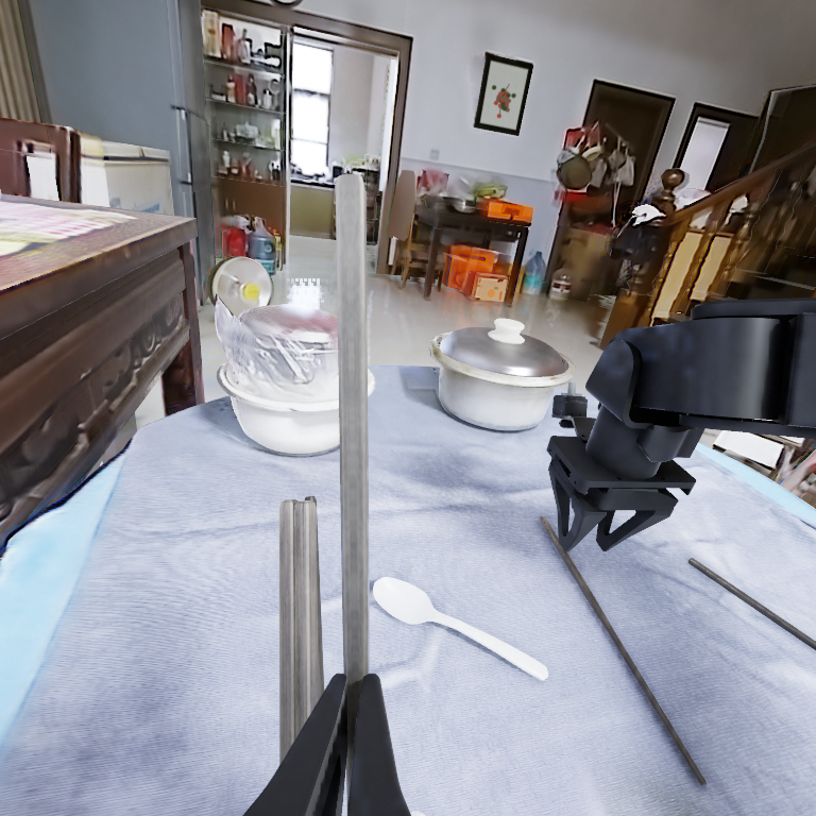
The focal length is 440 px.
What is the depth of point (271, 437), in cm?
51.9
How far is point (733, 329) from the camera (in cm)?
25.4
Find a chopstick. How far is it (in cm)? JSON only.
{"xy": [544, 523], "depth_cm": 48.7}
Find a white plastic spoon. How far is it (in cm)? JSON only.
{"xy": [400, 604], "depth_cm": 37.2}
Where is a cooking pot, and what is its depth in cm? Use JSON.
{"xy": [495, 397], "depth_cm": 64.4}
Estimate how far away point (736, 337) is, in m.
0.254
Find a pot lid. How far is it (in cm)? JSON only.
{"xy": [546, 361], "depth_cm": 64.1}
